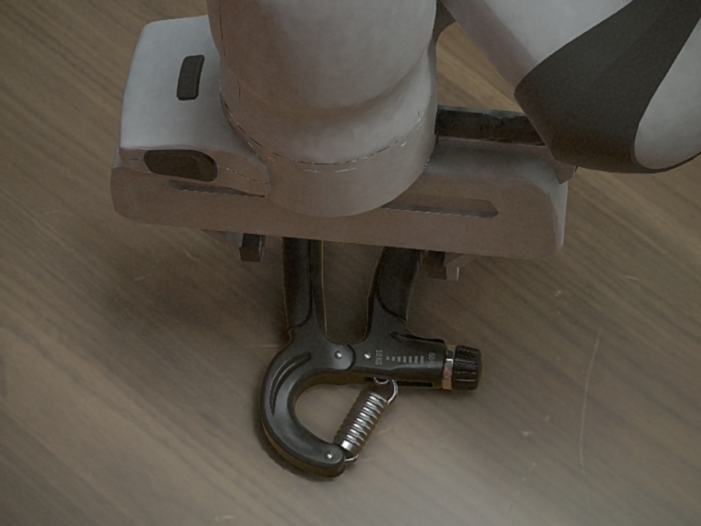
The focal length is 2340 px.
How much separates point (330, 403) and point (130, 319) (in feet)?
0.350

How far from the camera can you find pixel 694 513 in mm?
1064

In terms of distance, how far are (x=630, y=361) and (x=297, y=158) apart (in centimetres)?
24.6

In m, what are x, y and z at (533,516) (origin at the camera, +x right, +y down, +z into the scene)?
(0.083, 0.115, 1.067)

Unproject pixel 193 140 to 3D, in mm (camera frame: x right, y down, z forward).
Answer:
(-64, -50, 953)

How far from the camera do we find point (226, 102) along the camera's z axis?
938 mm

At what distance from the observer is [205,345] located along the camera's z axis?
1112 mm

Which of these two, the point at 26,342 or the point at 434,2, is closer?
the point at 434,2

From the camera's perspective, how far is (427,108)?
0.940m

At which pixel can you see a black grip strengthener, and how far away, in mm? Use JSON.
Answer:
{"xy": [303, 264], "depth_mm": 1103}

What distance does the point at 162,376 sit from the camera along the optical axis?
43.55 inches

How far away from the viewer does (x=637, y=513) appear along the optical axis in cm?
106.5

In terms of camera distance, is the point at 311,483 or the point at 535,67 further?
the point at 311,483

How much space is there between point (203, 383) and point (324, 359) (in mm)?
62

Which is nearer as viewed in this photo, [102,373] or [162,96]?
[162,96]

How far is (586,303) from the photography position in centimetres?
111.4

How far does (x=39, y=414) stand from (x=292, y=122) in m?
0.259

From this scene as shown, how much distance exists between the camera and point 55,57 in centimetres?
118.9
